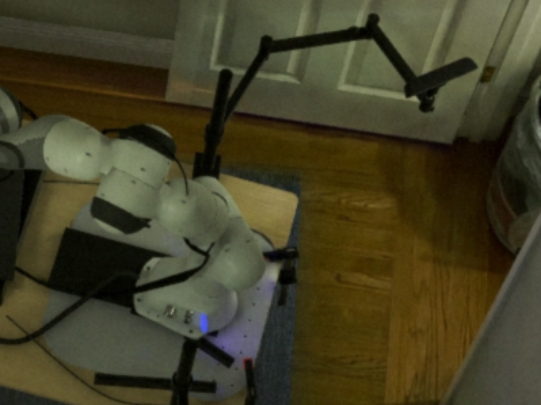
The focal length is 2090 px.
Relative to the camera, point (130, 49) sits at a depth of 5.74 m.
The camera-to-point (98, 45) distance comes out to 5.74 m.
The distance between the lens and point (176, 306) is 4.46 m.
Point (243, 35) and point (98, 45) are 0.52 m apart.
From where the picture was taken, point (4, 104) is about 4.17 m away.
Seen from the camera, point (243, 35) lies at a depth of 5.41 m.
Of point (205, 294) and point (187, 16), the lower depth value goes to point (205, 294).
